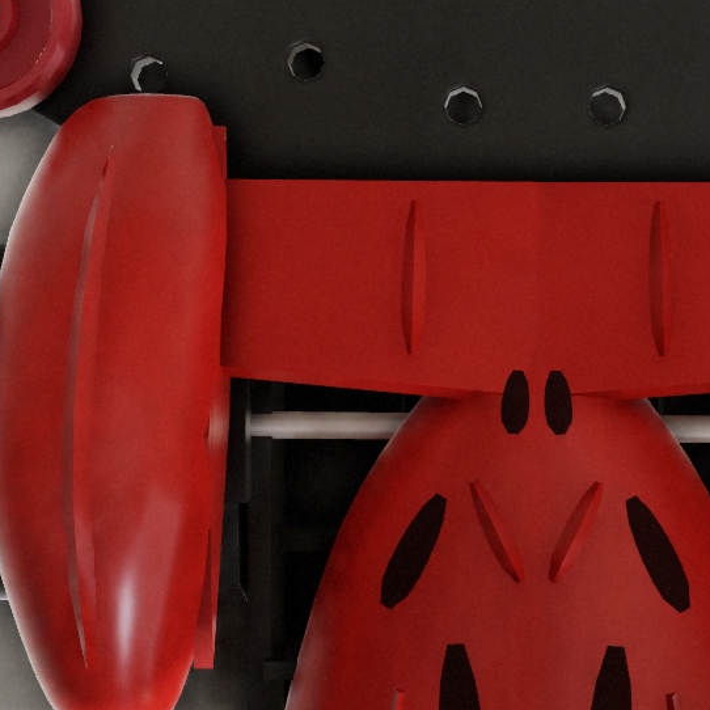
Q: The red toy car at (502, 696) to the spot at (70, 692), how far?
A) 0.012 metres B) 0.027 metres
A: B
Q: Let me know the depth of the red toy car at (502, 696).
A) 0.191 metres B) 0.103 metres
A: B
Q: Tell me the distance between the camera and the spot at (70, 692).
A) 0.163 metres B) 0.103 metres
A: B
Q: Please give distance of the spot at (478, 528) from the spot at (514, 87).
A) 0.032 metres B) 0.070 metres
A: A
